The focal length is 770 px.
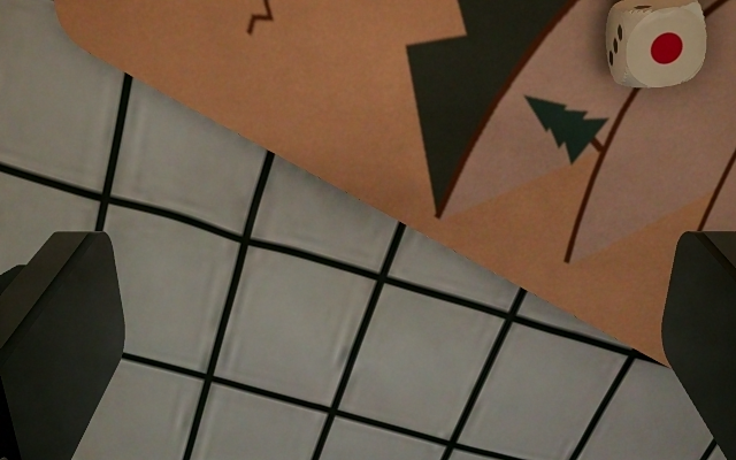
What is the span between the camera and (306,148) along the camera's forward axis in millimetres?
192

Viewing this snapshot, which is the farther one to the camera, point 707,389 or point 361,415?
point 361,415

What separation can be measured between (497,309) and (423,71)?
72 mm

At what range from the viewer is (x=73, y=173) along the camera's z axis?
0.20 m

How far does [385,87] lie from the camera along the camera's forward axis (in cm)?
18.5

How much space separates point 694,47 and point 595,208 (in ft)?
0.16

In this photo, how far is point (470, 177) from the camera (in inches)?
7.66

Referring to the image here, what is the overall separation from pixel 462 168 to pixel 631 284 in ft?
0.19

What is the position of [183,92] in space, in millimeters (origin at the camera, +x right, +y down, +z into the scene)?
(-45, -33, 186)

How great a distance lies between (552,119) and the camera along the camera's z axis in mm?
188

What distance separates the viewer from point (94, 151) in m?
0.20

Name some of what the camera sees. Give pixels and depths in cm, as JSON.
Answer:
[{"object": "white die", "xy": [671, 54], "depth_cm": 16.4}]

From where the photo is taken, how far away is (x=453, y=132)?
19.0cm

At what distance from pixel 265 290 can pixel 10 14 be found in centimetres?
9.3

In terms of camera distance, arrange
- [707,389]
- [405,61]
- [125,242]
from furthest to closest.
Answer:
[125,242] > [405,61] > [707,389]

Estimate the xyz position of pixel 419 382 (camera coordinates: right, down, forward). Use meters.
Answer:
(0.015, 0.045, 0.225)

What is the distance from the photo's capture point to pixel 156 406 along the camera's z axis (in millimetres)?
229

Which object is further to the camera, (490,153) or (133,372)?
(133,372)
